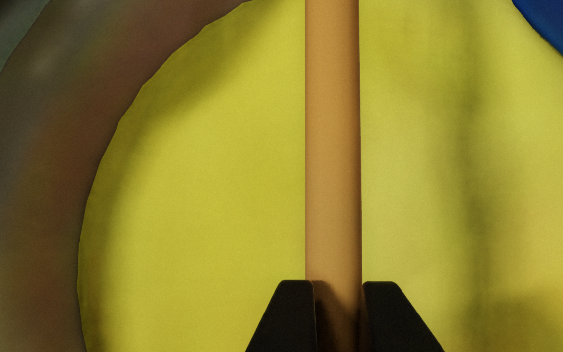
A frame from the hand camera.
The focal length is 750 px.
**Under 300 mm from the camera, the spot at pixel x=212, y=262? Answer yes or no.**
yes

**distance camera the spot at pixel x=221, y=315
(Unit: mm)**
147

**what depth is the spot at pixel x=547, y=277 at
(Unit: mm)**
152

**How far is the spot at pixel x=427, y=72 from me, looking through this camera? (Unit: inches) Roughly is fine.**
6

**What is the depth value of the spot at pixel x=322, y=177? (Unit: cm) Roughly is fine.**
9

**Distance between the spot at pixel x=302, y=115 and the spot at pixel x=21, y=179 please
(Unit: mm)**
54

